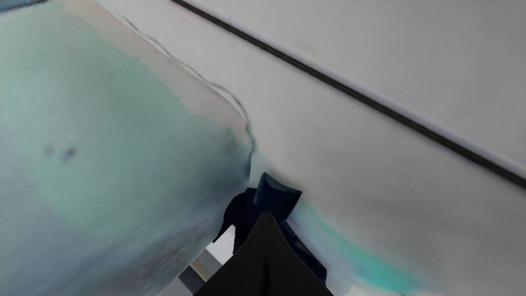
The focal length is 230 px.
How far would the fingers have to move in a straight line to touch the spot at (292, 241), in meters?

0.048m

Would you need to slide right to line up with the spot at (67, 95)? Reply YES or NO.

NO

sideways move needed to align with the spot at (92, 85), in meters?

left by 0.079m

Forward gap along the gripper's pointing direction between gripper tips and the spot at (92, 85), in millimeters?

18mm

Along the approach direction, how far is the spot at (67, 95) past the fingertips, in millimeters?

11mm

